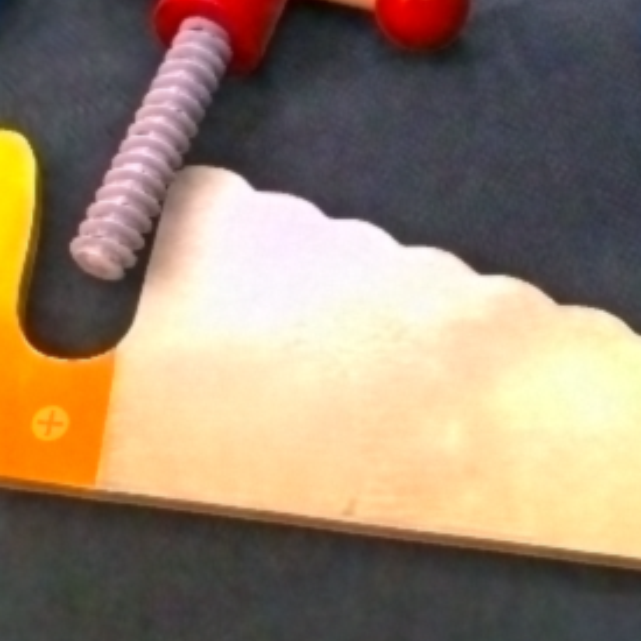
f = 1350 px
Pick the nearer of point (271,127) and the saw near (388,388).
=> saw near (388,388)
Pick the nearer of point (325,122) and point (618,472).
=> point (618,472)
Measure the straight-line distance from the saw near (388,388) to point (24,336). I need it in cm. Just the number.
=> 7.0
